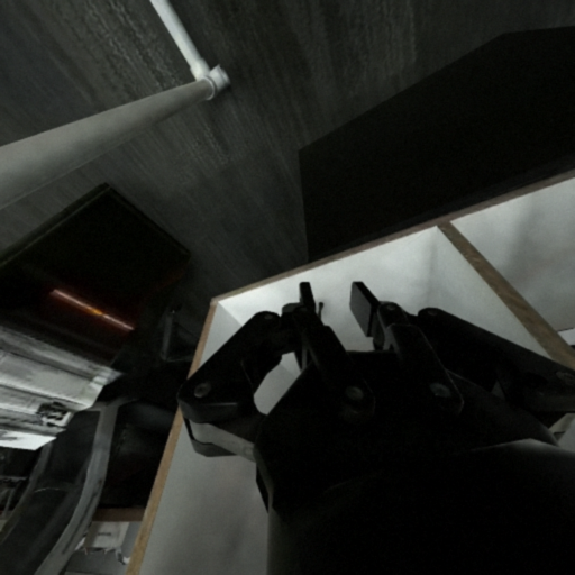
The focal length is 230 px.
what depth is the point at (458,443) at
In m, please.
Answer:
0.061 m
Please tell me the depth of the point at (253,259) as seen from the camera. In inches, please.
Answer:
38.2 in
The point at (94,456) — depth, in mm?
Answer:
701 mm
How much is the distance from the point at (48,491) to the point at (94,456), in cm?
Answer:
33.0 cm
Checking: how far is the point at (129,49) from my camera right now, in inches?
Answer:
21.3 in
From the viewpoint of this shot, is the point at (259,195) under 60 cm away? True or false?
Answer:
False
